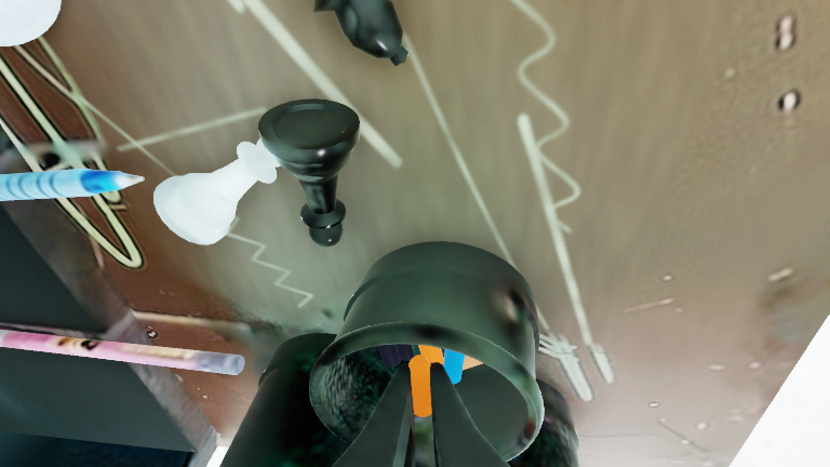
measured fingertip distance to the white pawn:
7.7 cm.
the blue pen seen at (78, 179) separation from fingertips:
10.4 cm.
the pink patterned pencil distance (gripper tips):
14.1 cm.
